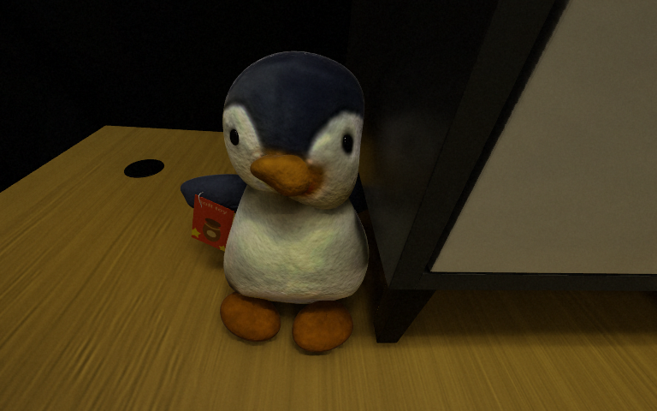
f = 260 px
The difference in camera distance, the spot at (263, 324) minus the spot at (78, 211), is -11.5 centimeters.
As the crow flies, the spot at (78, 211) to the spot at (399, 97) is 41.6 centimeters.
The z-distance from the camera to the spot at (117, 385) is 20.1 centimeters.
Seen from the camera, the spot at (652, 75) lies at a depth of 8.2 centimeters.
